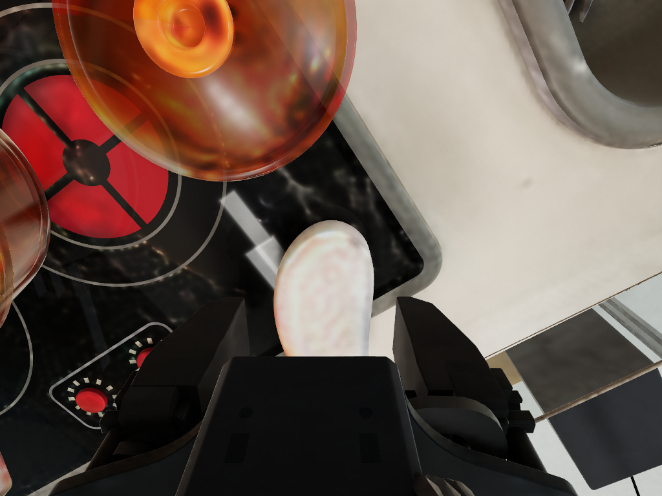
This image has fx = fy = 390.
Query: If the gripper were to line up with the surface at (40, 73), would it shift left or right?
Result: left
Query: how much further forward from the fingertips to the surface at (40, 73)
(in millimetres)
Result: 16
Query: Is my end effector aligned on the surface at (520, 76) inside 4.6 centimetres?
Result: No
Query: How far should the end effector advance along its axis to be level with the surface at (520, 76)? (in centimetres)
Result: 1.9
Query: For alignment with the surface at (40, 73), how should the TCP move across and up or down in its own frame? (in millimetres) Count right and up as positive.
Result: -84, 77
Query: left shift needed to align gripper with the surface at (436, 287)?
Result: No
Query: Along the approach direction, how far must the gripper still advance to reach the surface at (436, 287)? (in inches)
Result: 0.7
